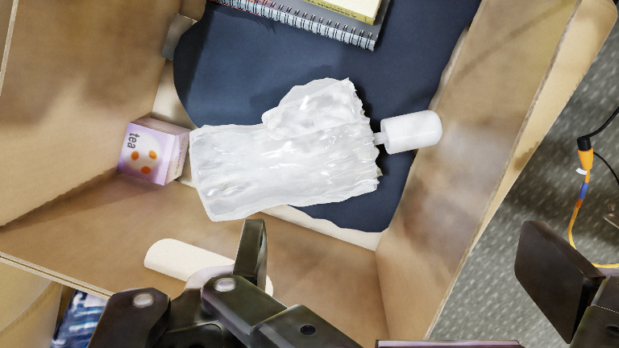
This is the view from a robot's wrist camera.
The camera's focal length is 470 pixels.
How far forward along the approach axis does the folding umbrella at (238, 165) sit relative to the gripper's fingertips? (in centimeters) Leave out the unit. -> 26.9
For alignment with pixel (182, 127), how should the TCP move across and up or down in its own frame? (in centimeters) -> left 17.1; down 5.6
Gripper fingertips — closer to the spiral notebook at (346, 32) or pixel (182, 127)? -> spiral notebook at (346, 32)
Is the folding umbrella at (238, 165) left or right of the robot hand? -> left
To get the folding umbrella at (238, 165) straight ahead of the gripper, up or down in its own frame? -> down
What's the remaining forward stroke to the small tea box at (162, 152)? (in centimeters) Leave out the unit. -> 32.6
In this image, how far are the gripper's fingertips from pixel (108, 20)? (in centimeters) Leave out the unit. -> 32.2
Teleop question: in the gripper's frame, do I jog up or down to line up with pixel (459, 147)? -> down
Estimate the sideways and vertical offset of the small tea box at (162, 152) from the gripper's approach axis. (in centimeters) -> left 18.1; down 7.0
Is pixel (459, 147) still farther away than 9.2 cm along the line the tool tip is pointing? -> Yep
